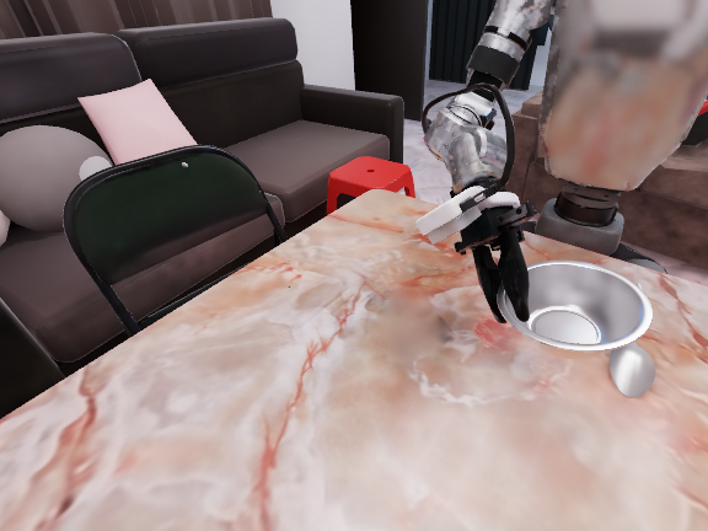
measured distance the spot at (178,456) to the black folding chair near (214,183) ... 0.774 m
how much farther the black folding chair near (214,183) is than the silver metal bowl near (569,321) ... 0.633 m
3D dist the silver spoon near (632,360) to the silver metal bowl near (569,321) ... 0.086 m
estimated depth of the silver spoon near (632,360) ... 0.360 m
